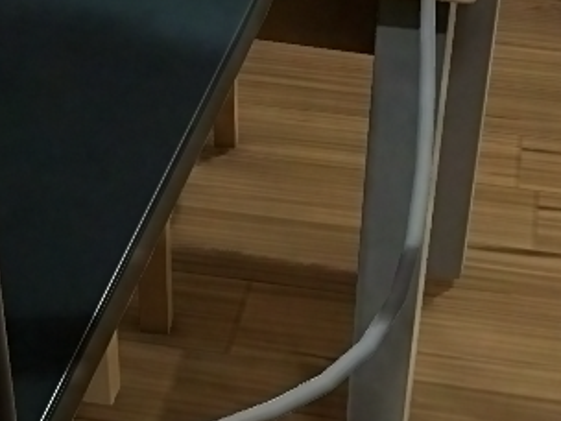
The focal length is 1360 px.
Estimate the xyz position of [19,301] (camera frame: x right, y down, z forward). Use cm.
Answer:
(-8.1, 2.8, 41.8)

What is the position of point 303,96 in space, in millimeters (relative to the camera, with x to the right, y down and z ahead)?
(38, -185, 2223)

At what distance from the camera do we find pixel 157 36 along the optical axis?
0.562 m

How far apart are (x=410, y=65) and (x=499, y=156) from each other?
1.199 meters

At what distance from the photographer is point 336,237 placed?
1906 millimetres

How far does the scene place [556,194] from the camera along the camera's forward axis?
79.07 inches

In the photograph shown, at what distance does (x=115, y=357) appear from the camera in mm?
1596

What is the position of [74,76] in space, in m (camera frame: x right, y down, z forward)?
(-0.080, -0.052, 0.532)

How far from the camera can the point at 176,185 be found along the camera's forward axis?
490 mm

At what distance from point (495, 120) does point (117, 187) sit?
1.758m

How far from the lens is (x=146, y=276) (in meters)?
1.669

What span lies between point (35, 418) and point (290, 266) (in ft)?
4.833

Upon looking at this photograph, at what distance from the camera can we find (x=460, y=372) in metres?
1.679

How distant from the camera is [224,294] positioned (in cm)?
179.3

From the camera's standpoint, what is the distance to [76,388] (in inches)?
15.73
